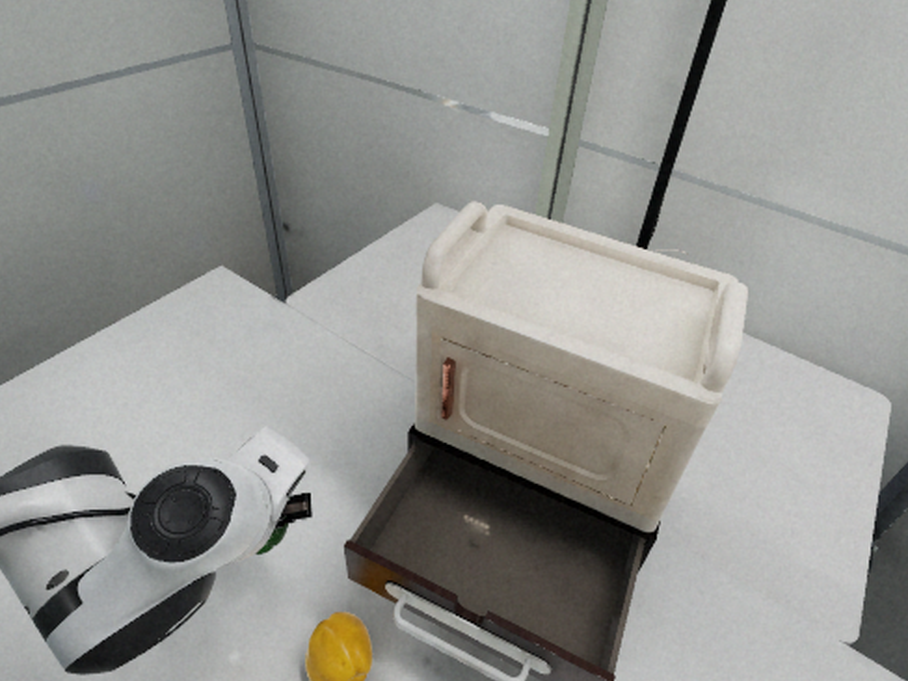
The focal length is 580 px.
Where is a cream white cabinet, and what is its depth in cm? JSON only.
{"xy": [512, 387], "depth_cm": 68.6}
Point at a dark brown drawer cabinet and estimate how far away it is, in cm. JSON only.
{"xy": [432, 549], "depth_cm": 77.5}
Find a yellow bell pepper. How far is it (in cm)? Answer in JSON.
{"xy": [341, 659], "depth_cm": 71.5}
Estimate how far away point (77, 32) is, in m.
1.374
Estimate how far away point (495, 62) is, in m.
1.374
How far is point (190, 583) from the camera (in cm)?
45.7
